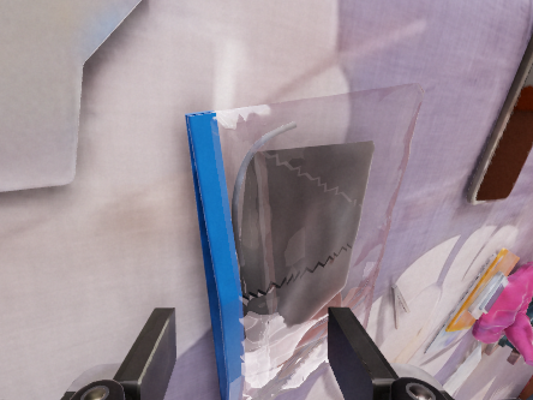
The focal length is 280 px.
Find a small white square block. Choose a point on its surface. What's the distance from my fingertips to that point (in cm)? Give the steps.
Where the fingertips would meet: pixel (251, 323), depth ≈ 11.4 cm
Small white square block: pixel (479, 298), depth ≈ 34.1 cm
Ahead = object depth - fingertip depth = 34.1 - 11.4 = 22.7 cm
Right of the fingertips ≈ 29.1 cm
Down from the fingertips ≈ 8.6 cm
Total distance = sqrt(ahead^2 + right^2 + down^2) = sqrt(22.7^2 + 29.1^2 + 8.6^2) = 37.9 cm
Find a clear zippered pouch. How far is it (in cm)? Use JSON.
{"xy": [259, 228], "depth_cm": 10.3}
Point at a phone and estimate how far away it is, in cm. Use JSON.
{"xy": [526, 111], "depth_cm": 21.4}
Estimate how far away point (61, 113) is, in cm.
7.4
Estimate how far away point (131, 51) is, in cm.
8.4
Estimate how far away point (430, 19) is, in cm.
14.1
